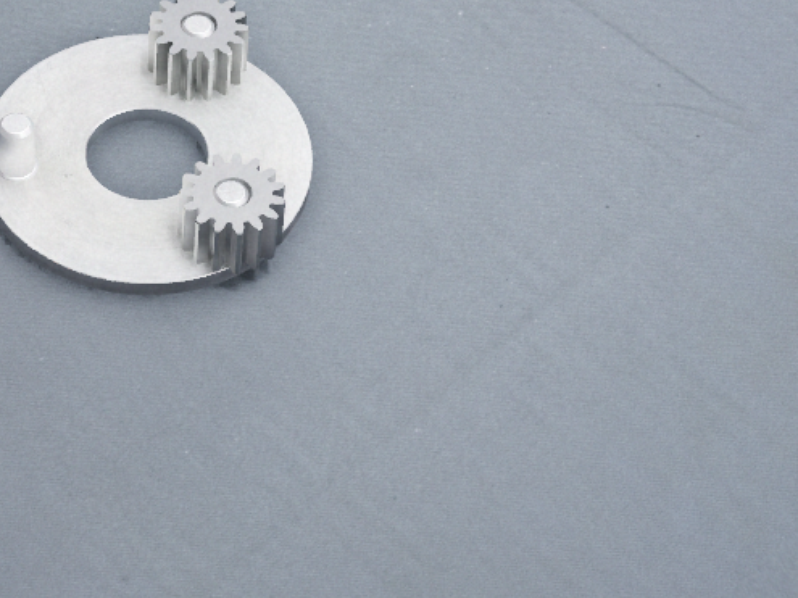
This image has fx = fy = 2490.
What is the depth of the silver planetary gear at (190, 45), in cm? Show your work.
Physical span ≈ 4.2 cm
Opposite edges: (148, 43), (247, 48)
Apparent span = √((247 - 148)² + (48 - 43)²) = 99 px
Distance from the camera = focal length · physical span / apparent span = 2490 · 4.2 / 99 = 105.6 cm
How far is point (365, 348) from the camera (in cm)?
97.7
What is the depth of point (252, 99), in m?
1.053
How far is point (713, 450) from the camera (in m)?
0.953
